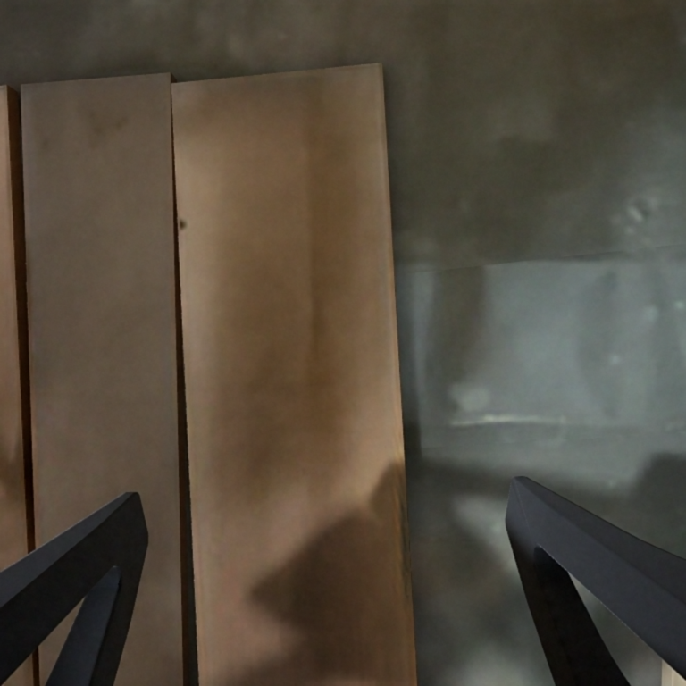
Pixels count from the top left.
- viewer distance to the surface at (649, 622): 66 millimeters
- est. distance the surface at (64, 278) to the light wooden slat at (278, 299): 73 millimeters
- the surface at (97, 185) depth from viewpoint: 165 millimeters
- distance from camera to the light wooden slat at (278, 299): 159 millimeters
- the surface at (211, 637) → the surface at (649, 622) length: 136 millimeters
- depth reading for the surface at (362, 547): 155 millimeters
